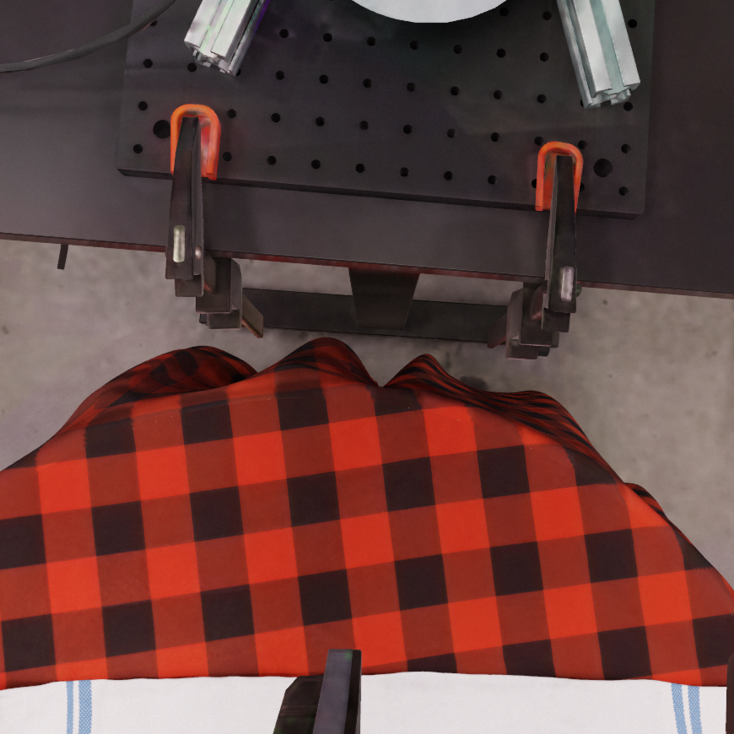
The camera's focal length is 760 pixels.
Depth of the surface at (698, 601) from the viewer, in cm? 63.1 centimetres
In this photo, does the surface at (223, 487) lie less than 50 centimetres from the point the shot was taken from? no
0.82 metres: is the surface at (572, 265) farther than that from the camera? no
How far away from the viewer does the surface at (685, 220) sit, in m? 0.442 metres
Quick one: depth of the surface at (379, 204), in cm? 44.4 centimetres
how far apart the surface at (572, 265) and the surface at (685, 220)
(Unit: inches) 3.9 inches
